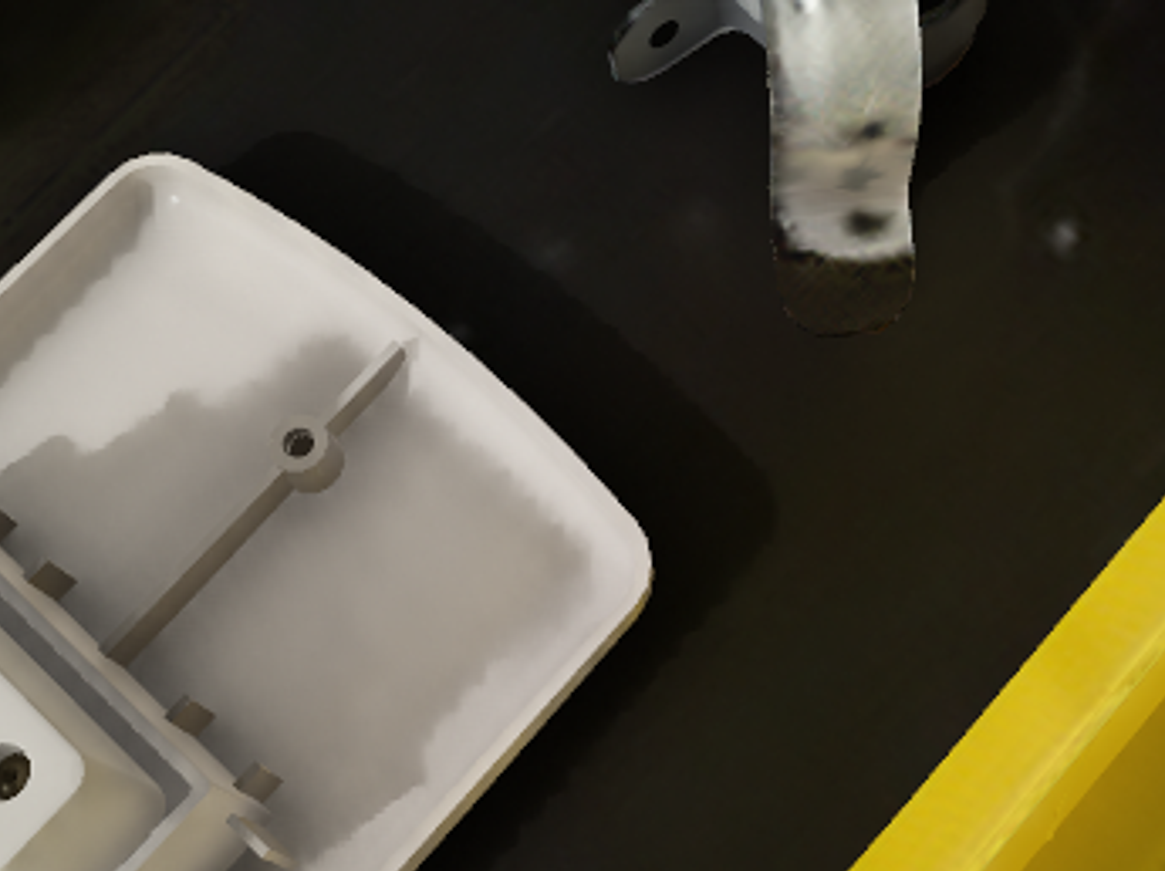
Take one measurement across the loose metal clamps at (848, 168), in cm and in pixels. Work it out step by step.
Actual span ~ 1.5 cm
Edges: (769, 168), (910, 168)
Span in the image = 910 - 769 = 141 px
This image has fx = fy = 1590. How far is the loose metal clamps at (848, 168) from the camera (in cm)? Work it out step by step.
Depth = focal length * actual span / span in the image = 1590 * 1.5 / 141 = 16.9 cm
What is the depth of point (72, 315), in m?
0.18
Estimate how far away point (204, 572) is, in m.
0.16
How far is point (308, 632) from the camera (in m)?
0.16
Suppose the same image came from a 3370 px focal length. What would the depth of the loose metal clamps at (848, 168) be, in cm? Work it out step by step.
Depth = focal length * actual span / span in the image = 3370 * 1.5 / 141 = 35.9 cm
